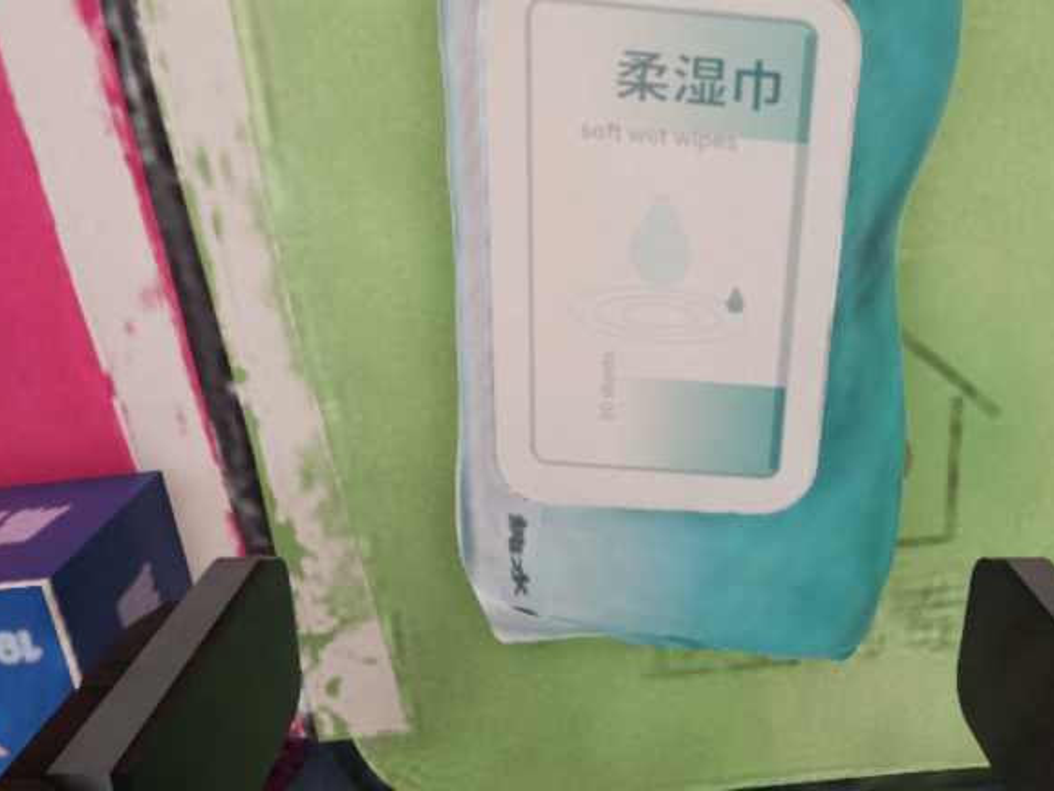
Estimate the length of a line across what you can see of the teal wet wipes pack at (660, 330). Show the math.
Real span ≈ 9.2 cm
Opposite edges: (456, 330), (899, 330)
Span in pixels = 899 − 456 = 443 px
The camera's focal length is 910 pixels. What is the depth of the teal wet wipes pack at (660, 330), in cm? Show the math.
Distance = focal length × real span / span in pixels = 910 × 9.2 / 443 = 18.9 cm
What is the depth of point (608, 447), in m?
0.18
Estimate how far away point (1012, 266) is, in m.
0.21
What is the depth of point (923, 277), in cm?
21.4
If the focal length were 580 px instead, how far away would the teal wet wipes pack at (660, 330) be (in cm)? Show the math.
Distance = focal length × real span / span in pixels = 580 × 9.2 / 443 = 12.0 cm
